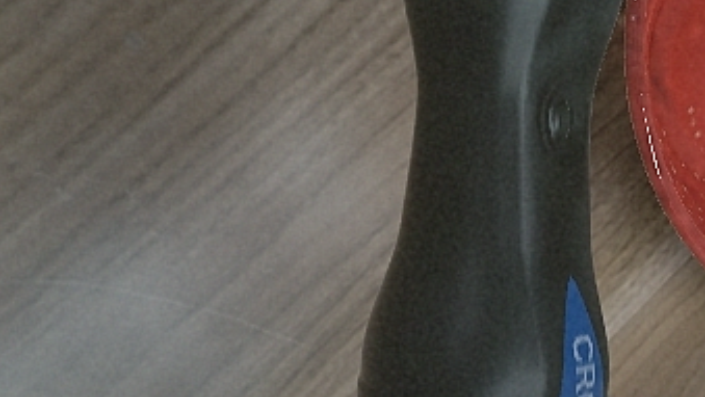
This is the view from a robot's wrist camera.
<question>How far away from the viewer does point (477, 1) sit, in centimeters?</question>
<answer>11.7 centimeters</answer>
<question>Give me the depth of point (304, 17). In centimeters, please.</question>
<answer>29.5 centimeters</answer>
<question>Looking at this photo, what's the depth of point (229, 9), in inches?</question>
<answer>11.3 inches</answer>
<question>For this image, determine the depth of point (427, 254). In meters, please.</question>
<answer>0.124 meters</answer>
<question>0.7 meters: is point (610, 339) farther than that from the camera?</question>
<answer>No</answer>
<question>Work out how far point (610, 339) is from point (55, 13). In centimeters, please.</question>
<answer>19.0 centimeters</answer>
